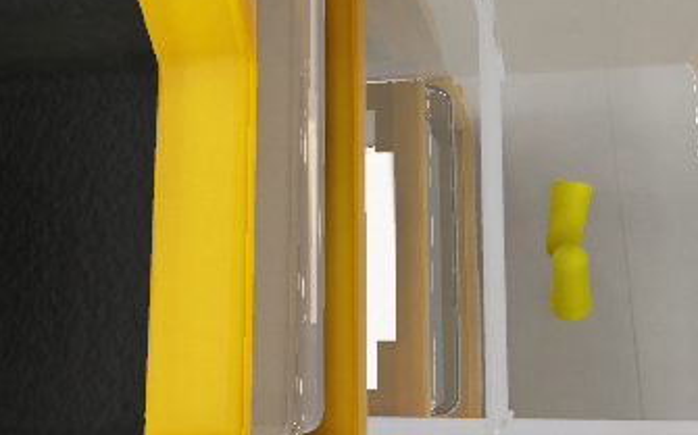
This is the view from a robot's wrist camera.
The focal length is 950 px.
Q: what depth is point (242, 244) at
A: approximately 13 cm
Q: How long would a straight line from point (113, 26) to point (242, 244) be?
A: approximately 4 cm
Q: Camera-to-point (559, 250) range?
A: approximately 28 cm
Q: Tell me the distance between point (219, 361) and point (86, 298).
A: approximately 2 cm
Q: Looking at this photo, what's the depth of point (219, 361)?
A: approximately 12 cm
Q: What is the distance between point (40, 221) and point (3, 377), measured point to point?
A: approximately 2 cm
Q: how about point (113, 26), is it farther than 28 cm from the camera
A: no
